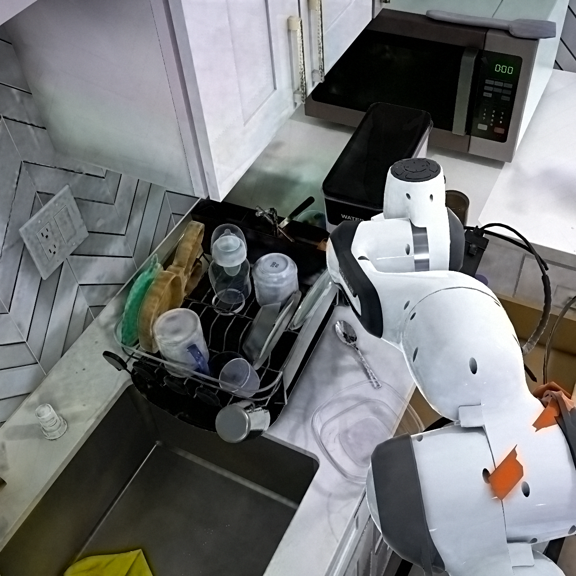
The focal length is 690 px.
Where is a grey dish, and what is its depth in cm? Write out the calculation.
Location: (258, 325)
Opposite edges: (247, 356), (272, 303)
Size in pixels = √((272 − 247)² + (356 − 303)²) = 59 px
Actual size ≈ 10.2 cm
Distance = focal length × actual size ÷ size in pixels = 690 × 10.2 ÷ 59 = 119.3 cm
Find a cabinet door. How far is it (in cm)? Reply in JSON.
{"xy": [263, 46], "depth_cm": 102.6}
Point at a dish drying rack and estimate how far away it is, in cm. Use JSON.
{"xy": [206, 396], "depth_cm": 109.9}
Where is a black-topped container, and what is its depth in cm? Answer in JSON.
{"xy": [367, 158], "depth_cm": 126.3}
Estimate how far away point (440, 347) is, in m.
0.605
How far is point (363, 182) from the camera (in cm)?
121.8
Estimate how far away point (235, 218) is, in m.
1.366
